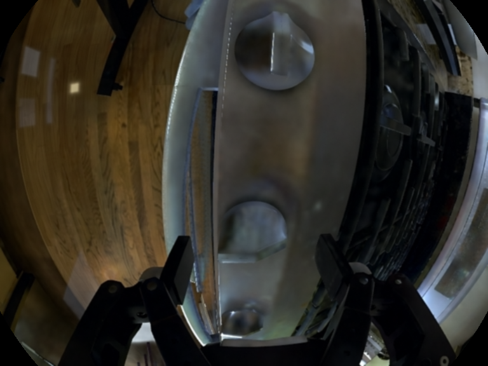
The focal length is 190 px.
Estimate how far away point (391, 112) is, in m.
0.168
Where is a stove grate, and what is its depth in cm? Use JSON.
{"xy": [355, 210], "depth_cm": 14.0}
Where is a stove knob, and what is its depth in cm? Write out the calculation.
Position in the image: (247, 230)
Endpoints: (218, 232), (286, 232)
Size in pixels = 286 - 218 = 68 px
Actual size ≈ 4.4 cm
Distance from the camera = focal length × actual size / size in pixels = 190 × 4.4 / 68 = 12.3 cm
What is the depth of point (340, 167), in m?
0.126
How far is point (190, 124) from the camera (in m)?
0.157
